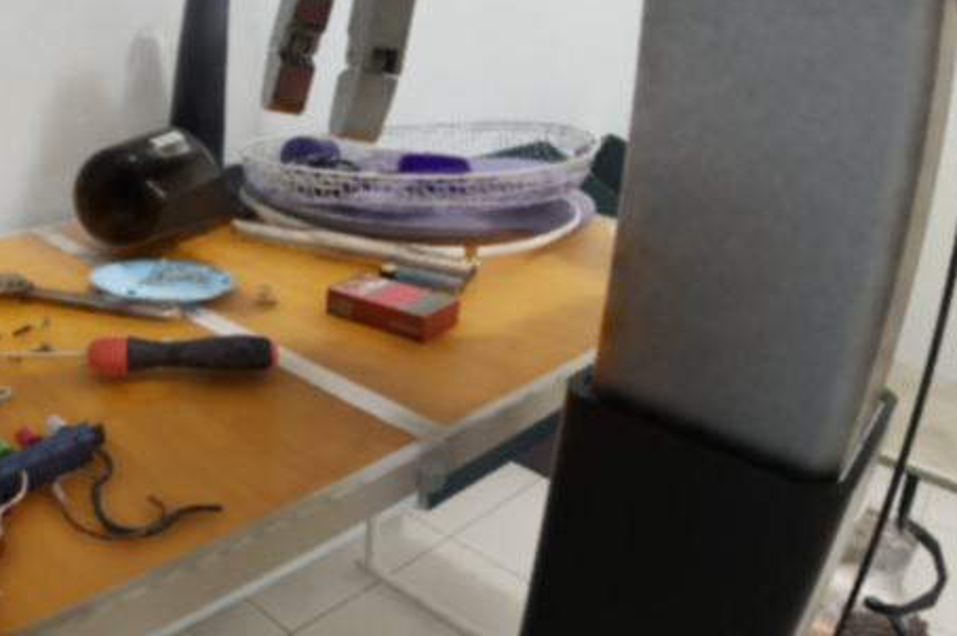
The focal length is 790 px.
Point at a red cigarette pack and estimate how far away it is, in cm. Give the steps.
Location: (367, 308)
Edges: (326, 290), (455, 325)
Span in the image = sqrt((455 - 326)^2 + (325 - 290)^2) = 134 px
Physical span: about 10.4 cm
Depth = focal length * physical span / span in the image = 790 * 10.4 / 134 = 61.3 cm
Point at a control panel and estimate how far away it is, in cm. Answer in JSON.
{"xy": [66, 443], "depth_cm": 39.3}
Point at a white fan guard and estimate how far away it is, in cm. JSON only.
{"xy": [483, 190], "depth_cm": 99.1}
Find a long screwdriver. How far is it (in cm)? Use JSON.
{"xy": [125, 348], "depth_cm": 49.2}
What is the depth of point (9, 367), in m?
0.505
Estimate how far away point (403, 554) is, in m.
1.433
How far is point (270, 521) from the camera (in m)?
0.373
